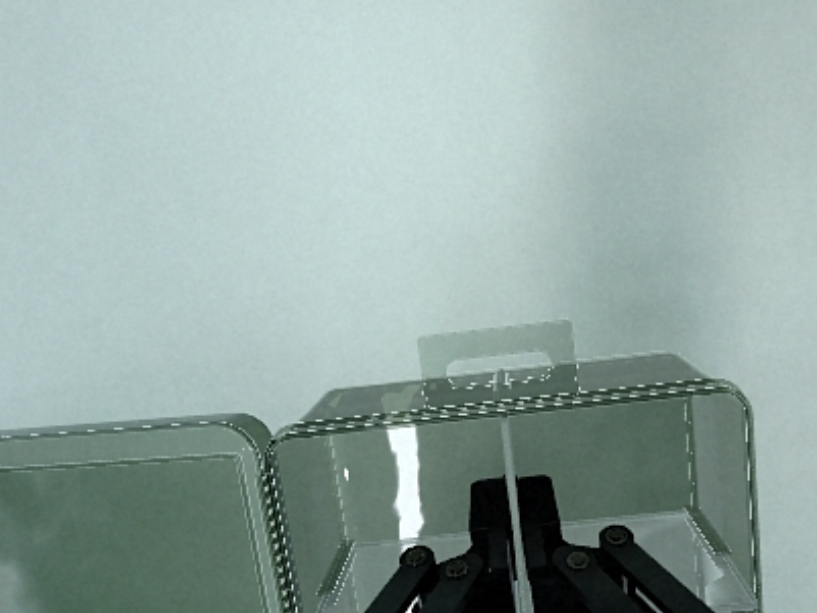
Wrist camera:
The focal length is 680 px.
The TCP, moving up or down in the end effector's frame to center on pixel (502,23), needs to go 4.2 inches up.
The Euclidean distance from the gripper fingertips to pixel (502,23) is 4.9 inches.
